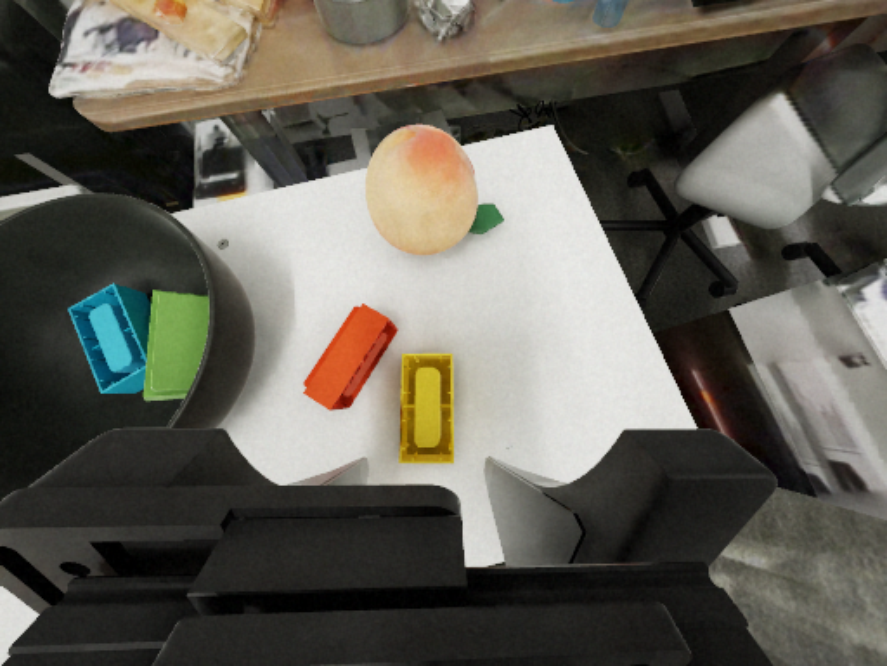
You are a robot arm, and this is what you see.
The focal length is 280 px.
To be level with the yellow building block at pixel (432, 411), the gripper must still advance 1.0 inches.
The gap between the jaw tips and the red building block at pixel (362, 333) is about 3.2 inches.
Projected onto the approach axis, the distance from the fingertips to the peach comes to 2.6 inches.
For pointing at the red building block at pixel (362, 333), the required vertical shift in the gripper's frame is up.
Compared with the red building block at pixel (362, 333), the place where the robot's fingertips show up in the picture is lower.
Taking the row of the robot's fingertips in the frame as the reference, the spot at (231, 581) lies below it.
